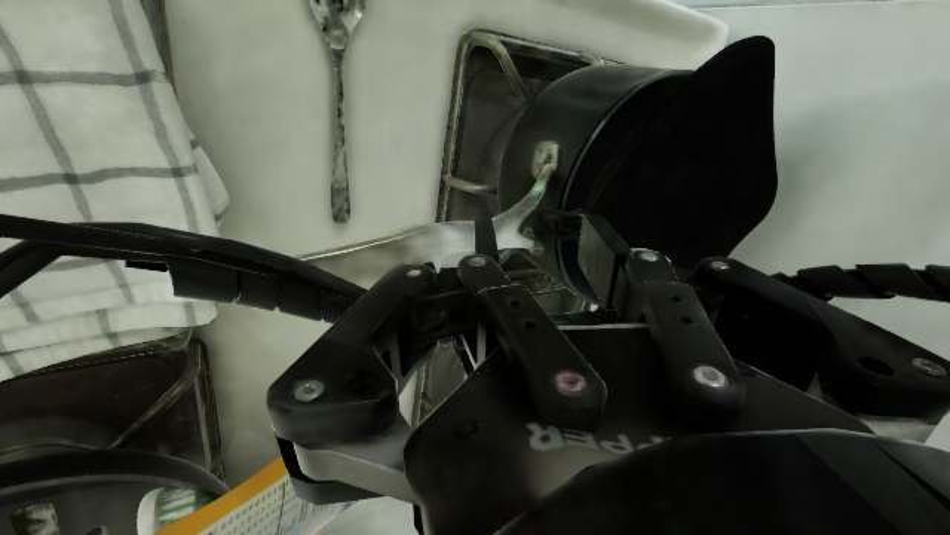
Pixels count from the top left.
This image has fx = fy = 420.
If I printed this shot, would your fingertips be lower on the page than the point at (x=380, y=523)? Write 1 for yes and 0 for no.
0
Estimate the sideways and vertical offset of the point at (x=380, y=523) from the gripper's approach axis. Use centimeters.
12.2 centimeters left and 39.8 centimeters down
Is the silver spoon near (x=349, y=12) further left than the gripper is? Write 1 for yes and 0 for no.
1
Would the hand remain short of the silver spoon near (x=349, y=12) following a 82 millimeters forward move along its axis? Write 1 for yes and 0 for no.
1
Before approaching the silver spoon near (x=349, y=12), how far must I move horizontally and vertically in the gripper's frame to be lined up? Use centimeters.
9.2 centimeters left and 8.8 centimeters up
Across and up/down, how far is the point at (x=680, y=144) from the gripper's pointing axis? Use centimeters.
11.9 centimeters right and 1.2 centimeters up
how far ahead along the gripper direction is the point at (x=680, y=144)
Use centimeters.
12.1 centimeters
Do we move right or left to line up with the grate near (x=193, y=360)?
left
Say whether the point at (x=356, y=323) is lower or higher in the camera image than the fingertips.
lower
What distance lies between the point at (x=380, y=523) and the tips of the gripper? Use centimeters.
43.7 centimeters
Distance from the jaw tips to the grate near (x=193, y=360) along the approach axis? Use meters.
0.071 meters
